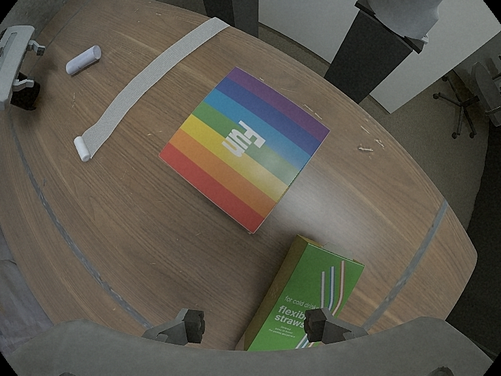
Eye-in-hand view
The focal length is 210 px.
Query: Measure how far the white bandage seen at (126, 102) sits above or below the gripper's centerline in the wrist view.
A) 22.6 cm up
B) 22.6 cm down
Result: A
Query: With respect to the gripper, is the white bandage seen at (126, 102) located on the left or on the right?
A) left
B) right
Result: A
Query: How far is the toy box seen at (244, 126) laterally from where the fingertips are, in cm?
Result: 0.6 cm to the left
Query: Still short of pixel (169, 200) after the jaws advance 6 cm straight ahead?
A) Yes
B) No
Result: A
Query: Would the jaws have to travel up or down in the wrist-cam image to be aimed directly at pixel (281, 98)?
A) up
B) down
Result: A
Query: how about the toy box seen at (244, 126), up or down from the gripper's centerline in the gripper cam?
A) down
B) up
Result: B
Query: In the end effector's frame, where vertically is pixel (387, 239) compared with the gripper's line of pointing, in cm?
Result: 1.6 cm up
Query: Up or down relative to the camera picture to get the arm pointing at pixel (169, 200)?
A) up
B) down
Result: A
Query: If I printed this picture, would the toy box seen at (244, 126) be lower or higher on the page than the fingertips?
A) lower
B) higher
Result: B
